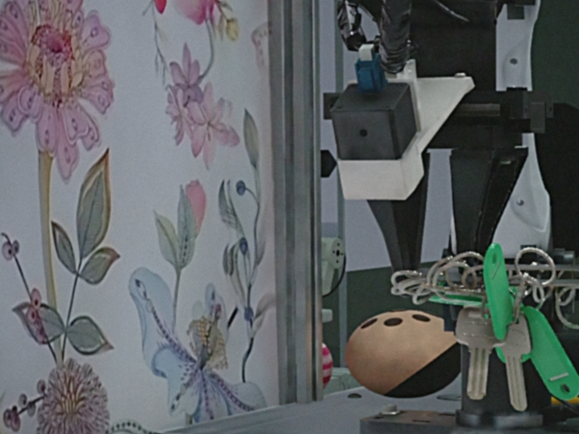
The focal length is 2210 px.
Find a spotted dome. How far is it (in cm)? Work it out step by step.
Position in the image: (414, 354)
Edges: (403, 309), (403, 398)
Span in pixels = 398 − 309 = 89 px
Physical span ≈ 7.9 cm
Depth = focal length × physical span / span in pixels = 2210 × 7.9 / 89 = 196.2 cm
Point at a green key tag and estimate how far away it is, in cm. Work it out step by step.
Position in the image: (494, 270)
Edges: (460, 310), (509, 330)
Span in pixels = √((509 − 460)² + (330 − 310)²) = 53 px
Physical span ≈ 2.5 cm
Depth = focal length × physical span / span in pixels = 2210 × 2.5 / 53 = 104.2 cm
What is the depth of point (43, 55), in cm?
157.2
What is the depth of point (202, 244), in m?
1.765
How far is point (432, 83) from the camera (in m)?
1.054
